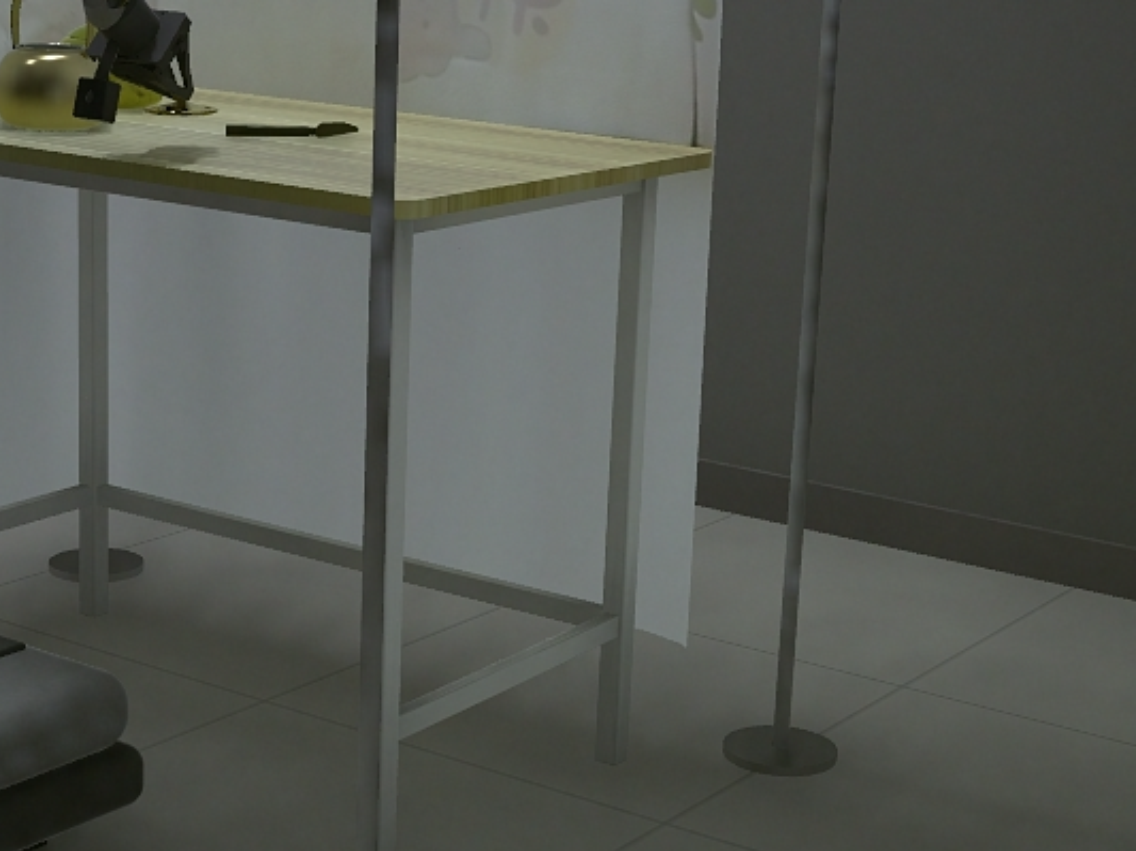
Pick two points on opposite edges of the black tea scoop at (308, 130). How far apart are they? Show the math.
Real size ~ 14.6 cm
Edges: (226, 130), (358, 130)
Size in the image = 358 - 226 = 132 px
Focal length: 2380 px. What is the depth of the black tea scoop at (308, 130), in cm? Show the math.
Depth = focal length * real size / size in the image = 2380 * 14.6 / 132 = 263.2 cm
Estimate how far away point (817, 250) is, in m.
2.76
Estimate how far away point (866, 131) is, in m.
3.73
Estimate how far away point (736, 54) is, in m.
3.84
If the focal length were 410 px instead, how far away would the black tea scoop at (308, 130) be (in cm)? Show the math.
Depth = focal length * real size / size in the image = 410 * 14.6 / 132 = 45.3 cm
